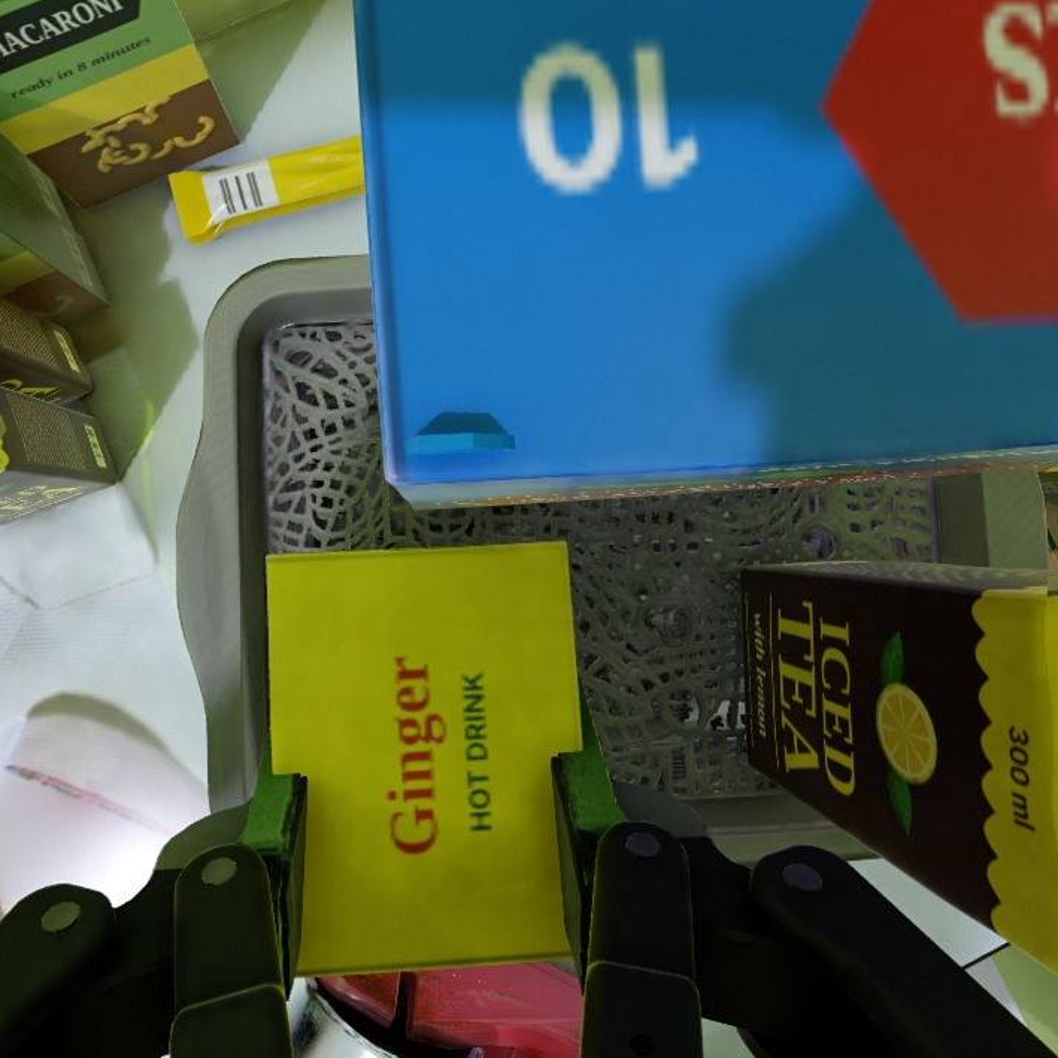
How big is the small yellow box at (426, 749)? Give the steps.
Physical size ≈ 6.5 cm
Edges: (414, 547), (440, 969)
Apparent size = √((440 - 414)² + (969 - 547)²) = 423 px
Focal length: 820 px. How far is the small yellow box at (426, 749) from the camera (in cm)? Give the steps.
Distance from the camera = focal length · physical size / apparent size = 820 · 6.5 / 423 = 12.6 cm
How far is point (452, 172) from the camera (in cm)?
5.8
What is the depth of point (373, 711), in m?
0.13
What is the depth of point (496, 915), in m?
0.13
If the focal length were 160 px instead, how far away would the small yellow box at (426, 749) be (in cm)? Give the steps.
Distance from the camera = focal length · physical size / apparent size = 160 · 6.5 / 423 = 2.5 cm
